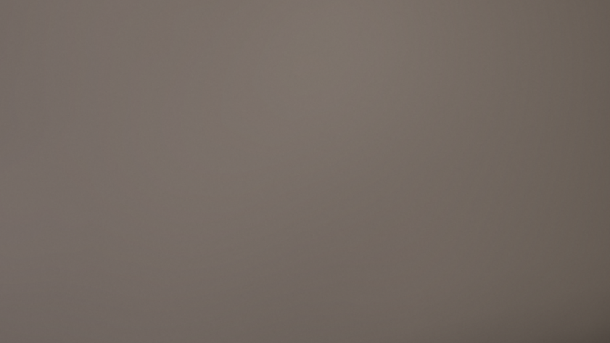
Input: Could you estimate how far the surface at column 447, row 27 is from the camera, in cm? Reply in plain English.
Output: Along the camera's viewing axis, the surface at column 447, row 27 is 100.4 cm out.
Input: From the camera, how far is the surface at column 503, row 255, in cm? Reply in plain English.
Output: The surface at column 503, row 255 appears at a camera distance of 110.3 cm.
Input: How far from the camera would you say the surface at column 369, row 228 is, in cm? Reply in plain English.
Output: The distance between the lens and the surface at column 369, row 228 is 106.0 cm.
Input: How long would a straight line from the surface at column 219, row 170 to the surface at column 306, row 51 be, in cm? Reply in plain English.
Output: The vector from the surface at column 219, row 170 to the surface at column 306, row 51 has a length of 7.4 cm.
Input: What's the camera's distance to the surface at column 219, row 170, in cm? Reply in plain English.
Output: The camera is separated from the surface at column 219, row 170 by 100.7 cm.
